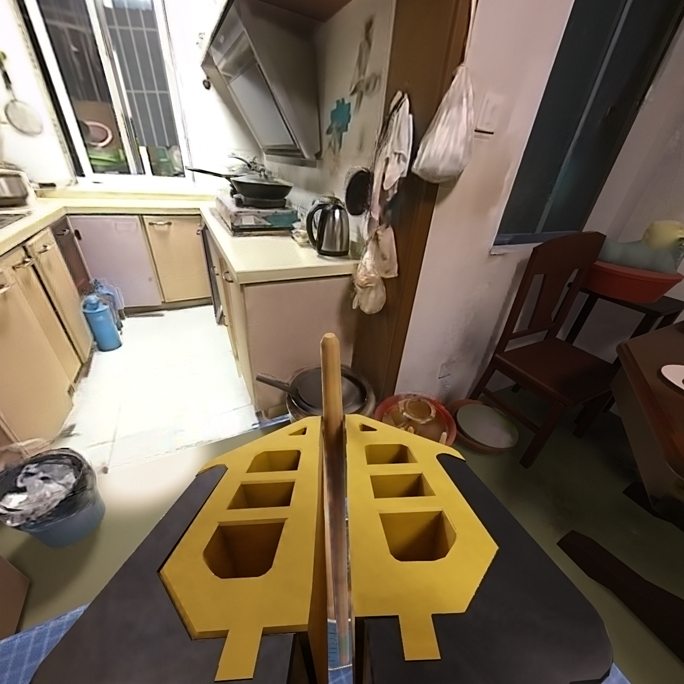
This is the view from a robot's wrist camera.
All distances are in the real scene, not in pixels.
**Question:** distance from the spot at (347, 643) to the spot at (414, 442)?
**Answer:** 189 mm

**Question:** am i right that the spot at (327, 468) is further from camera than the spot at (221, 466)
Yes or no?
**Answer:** yes

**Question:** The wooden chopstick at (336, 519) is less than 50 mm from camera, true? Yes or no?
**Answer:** no

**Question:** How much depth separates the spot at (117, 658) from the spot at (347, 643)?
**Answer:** 146 mm

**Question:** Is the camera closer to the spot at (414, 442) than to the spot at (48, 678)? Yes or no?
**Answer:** no

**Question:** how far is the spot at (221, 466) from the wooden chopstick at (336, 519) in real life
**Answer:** 68 mm

